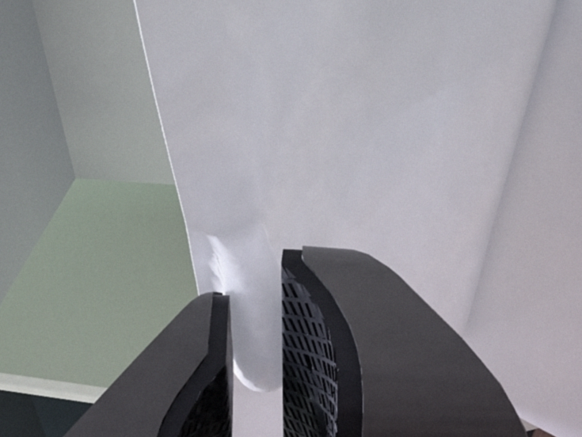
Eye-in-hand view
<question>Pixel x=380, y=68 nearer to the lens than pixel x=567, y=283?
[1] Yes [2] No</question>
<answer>[1] Yes</answer>
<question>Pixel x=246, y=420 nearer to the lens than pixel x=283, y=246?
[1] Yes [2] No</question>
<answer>[2] No</answer>
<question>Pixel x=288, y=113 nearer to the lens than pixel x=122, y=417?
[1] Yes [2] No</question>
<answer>[2] No</answer>
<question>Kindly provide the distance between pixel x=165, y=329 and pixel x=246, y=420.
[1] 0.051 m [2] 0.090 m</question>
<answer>[2] 0.090 m</answer>
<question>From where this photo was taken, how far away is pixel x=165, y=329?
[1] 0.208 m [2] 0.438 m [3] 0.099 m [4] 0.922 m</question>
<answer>[3] 0.099 m</answer>
